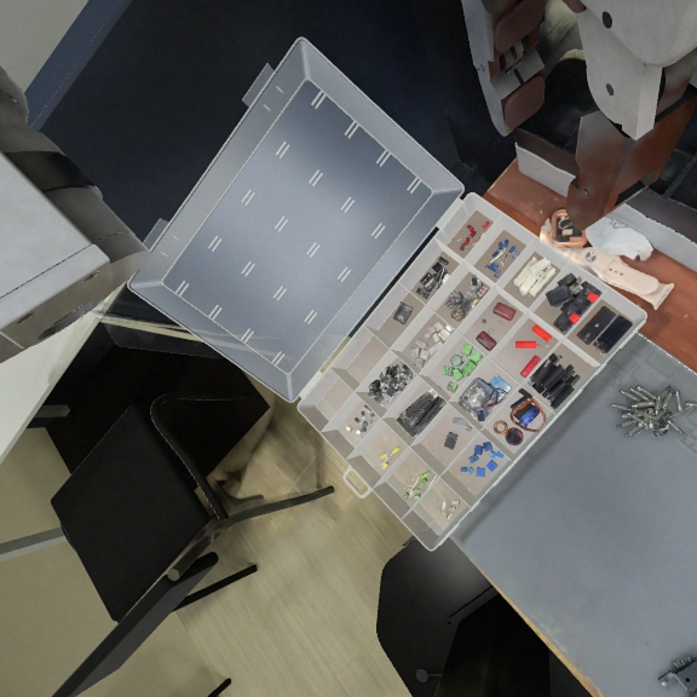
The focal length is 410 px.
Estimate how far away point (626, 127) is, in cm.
16.2
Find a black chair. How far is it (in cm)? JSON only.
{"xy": [119, 536], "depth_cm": 98.0}
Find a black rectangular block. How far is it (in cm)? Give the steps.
Location: (598, 326)
Opposite edges: (582, 340), (610, 309)
Size in the image = √((610 − 582)² + (340 − 309)²) = 42 px
Physical size ≈ 4.3 cm
Depth = focal length × physical size / size in the image = 410 × 4.3 / 42 = 42.0 cm
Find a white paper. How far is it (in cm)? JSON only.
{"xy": [602, 237], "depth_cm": 44.6}
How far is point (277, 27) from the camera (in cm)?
65.4
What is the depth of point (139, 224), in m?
0.727
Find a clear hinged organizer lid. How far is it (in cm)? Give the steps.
Location: (334, 214)
Opposite edges: (196, 337), (380, 108)
Size in the image = √((380 − 196)² + (337 − 108)²) = 294 px
Physical size ≈ 33.2 cm
Depth = focal length × physical size / size in the image = 410 × 33.2 / 294 = 46.3 cm
